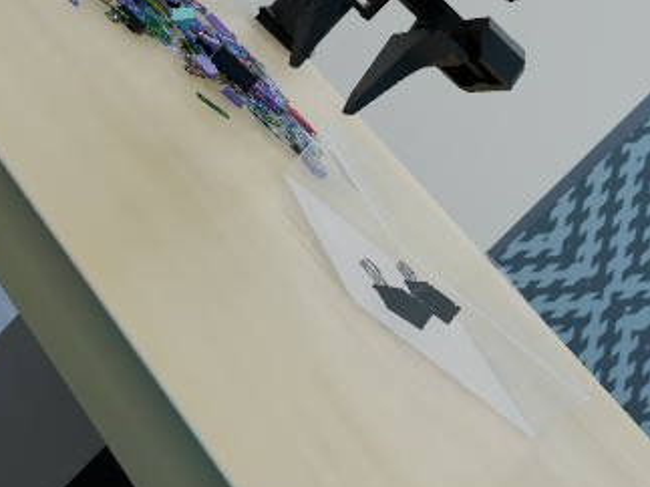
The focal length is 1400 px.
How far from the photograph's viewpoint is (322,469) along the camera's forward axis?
1.505ft

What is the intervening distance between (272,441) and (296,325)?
0.447 feet

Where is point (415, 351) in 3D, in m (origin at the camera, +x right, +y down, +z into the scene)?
(0.046, 0.055, 0.713)

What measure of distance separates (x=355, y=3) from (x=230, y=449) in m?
0.928

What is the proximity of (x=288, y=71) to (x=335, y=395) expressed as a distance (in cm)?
69.1

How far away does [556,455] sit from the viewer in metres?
0.784

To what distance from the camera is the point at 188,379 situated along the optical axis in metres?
0.428

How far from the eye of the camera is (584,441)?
89.1cm

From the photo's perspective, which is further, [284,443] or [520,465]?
[520,465]

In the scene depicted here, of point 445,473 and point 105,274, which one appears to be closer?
point 105,274

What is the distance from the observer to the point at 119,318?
42.3 centimetres

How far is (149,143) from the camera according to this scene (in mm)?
623

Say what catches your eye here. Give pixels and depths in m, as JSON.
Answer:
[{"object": "clear plastic box", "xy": [365, 206], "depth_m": 0.713}]

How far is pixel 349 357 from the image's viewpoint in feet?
1.970

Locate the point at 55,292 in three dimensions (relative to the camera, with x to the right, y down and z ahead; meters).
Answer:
(-0.083, 0.015, 0.430)

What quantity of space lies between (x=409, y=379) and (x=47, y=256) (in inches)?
10.24

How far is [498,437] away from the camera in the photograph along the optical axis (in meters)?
0.704

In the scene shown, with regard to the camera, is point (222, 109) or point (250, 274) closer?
point (250, 274)
